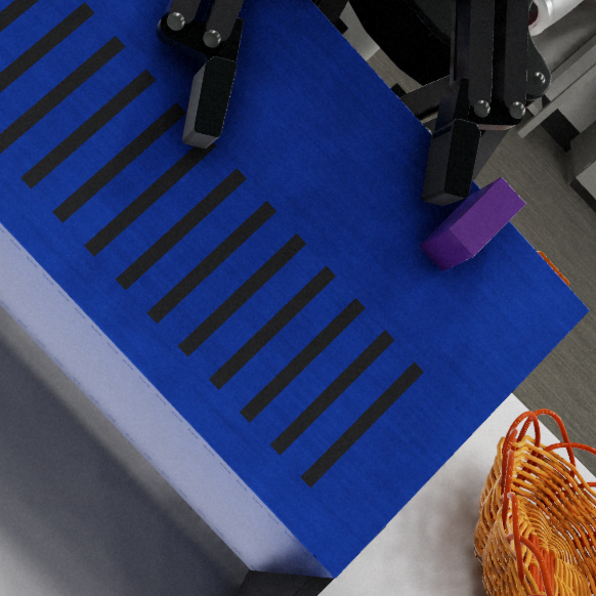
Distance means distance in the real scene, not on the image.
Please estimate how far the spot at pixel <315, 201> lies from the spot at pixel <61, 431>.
approx 11.6 centimeters
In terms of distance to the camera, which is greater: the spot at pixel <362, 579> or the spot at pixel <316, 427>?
I'd go with the spot at pixel <362, 579>.
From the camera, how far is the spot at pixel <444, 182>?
Somewhere near 37.5 centimeters.
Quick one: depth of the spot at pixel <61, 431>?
I'd say 43.7 centimeters.
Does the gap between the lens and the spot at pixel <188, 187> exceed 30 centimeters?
yes
